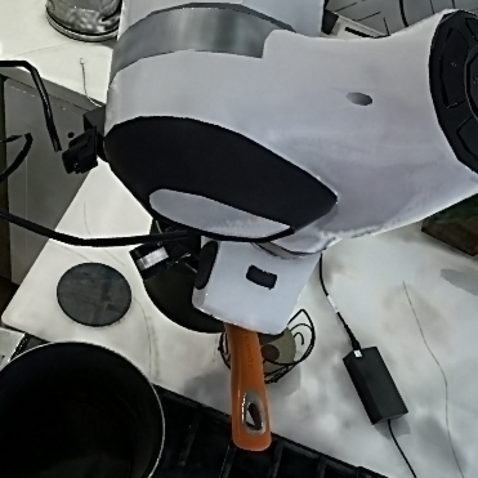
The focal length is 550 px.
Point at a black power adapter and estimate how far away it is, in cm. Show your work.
Location: (374, 396)
Edge pixels: (356, 349), (391, 420)
Apparent size = sqrt((391 - 356)^2 + (420 - 349)^2) = 79 px
True size ≈ 11.4 cm
Depth = focal length * true size / apparent size = 550 * 11.4 / 79 = 79.4 cm
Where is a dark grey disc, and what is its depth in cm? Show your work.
Location: (86, 299)
Edge pixels: (57, 295), (131, 295)
Apparent size = 131 - 57 = 74 px
True size ≈ 11.0 cm
Depth = focal length * true size / apparent size = 550 * 11.0 / 74 = 81.8 cm
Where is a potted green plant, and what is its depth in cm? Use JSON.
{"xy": [474, 227], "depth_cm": 99.0}
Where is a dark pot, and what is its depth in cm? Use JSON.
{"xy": [71, 454], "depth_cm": 67.4}
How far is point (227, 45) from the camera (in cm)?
21.8
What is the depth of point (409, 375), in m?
0.879
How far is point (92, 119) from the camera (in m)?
0.354
